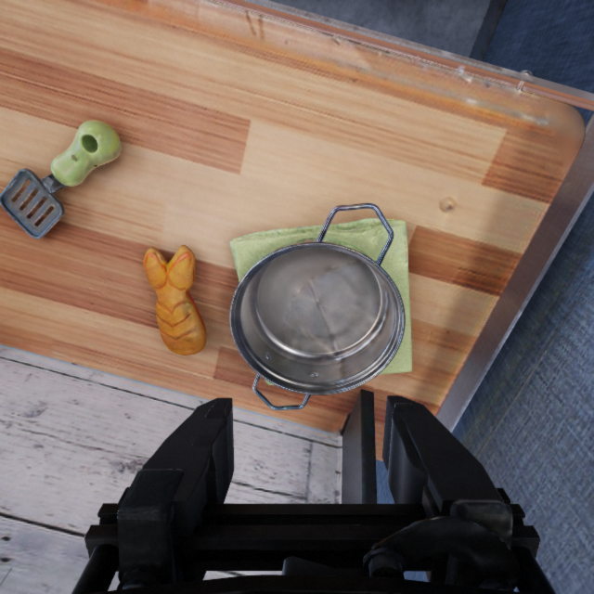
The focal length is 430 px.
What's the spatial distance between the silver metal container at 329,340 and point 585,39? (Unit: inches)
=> Around 14.1 in.
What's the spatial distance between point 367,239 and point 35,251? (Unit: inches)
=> Around 8.6 in.
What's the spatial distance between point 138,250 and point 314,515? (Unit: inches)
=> Around 8.8 in.
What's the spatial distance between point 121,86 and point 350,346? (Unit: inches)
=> Around 8.2 in.
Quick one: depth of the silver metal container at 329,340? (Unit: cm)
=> It's roughly 29.0 cm from the lens.
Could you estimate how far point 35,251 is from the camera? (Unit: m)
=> Point 35,251 sits about 0.288 m away.
